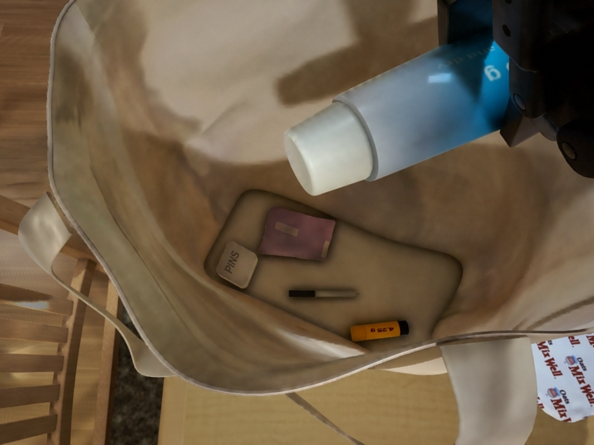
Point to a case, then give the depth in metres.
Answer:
(237, 262), 0.473 metres

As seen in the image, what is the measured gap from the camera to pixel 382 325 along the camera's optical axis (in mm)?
459

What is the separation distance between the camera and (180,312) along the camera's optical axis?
0.181 metres

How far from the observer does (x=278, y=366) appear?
0.175 metres

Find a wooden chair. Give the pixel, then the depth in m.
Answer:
[72, 335], 0.706 m

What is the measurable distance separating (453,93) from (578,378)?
14.51 inches

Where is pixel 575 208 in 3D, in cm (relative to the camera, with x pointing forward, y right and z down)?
(24.8, 16.3, -0.8)

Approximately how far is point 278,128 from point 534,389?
302 millimetres

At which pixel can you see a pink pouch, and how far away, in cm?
(291, 229), 49.7 cm

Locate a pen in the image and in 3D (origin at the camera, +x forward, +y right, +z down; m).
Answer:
(307, 293), at (0.476, 0.012, 0.080)

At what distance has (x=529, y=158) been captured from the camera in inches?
11.59

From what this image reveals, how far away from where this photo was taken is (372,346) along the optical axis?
46.6 centimetres

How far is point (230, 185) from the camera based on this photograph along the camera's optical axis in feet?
1.533

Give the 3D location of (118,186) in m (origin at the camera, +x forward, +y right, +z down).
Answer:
(0.245, -0.104, -0.021)

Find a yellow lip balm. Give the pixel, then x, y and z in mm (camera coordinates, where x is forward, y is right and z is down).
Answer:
(387,326), at (457, 98, 113)

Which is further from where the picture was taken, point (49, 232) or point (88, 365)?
point (88, 365)

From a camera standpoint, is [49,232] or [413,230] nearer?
[49,232]

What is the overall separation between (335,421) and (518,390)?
1.171 feet

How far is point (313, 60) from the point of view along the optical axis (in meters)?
0.296

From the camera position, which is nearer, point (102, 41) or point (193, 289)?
point (102, 41)

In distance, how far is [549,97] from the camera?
4.10 inches

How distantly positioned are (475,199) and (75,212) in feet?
1.085
